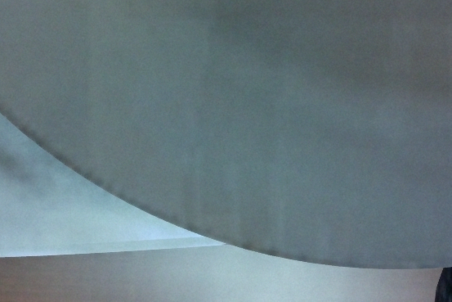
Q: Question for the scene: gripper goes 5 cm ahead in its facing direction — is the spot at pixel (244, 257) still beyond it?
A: No
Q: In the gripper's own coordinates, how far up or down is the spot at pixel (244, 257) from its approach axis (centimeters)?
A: Down 1.3 cm
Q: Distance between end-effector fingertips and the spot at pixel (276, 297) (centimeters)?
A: Around 3.8 cm
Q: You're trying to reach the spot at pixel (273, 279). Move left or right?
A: Right
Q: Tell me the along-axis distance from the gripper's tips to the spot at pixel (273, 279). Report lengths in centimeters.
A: Around 2.1 cm
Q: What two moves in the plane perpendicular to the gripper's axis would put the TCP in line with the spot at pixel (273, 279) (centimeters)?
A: Right 1.7 cm, down 2.0 cm
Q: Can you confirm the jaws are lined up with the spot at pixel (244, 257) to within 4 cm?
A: Yes
